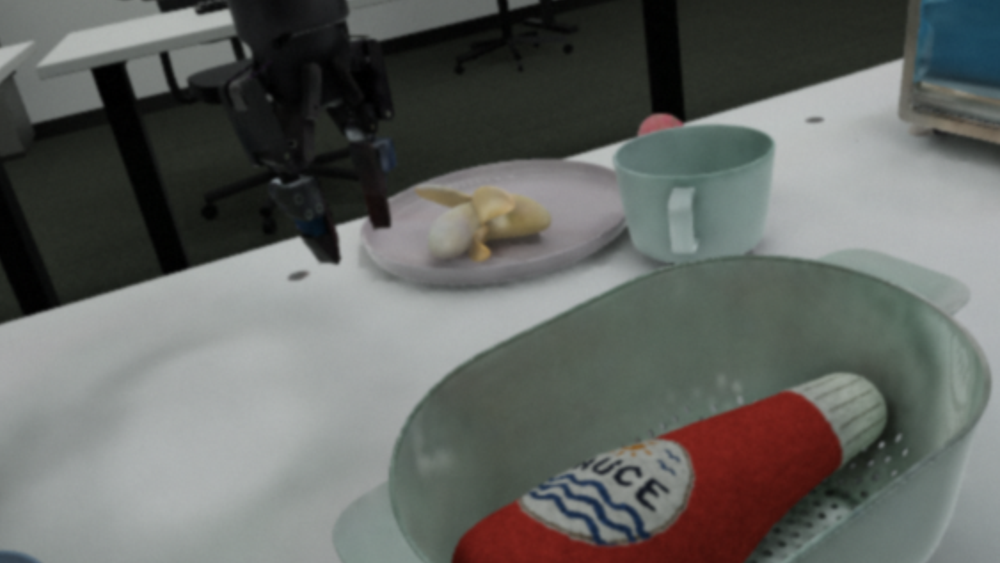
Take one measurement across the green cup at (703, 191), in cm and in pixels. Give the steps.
Actual span ≈ 11.6 cm
Edge pixels: (621, 202), (772, 182)
Span in the image = √((772 − 621)² + (202 − 182)²) = 152 px
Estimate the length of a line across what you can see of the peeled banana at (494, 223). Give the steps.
Actual span ≈ 10.3 cm
Edge pixels: (433, 222), (548, 225)
Span in the image = √((548 − 433)² + (225 − 222)²) = 115 px
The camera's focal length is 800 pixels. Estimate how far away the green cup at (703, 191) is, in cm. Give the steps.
Distance = focal length × actual span ÷ span in the image = 800 × 11.6 ÷ 152 = 61.1 cm
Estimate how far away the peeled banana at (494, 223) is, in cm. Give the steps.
Distance = focal length × actual span ÷ span in the image = 800 × 10.3 ÷ 115 = 71.7 cm
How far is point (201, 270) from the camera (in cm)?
81.8
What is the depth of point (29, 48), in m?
1.943
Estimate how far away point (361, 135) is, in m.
0.578
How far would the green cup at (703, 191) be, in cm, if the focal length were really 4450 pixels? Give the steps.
Distance = focal length × actual span ÷ span in the image = 4450 × 11.6 ÷ 152 = 339.6 cm
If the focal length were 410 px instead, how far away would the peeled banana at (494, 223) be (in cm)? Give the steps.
Distance = focal length × actual span ÷ span in the image = 410 × 10.3 ÷ 115 = 36.7 cm
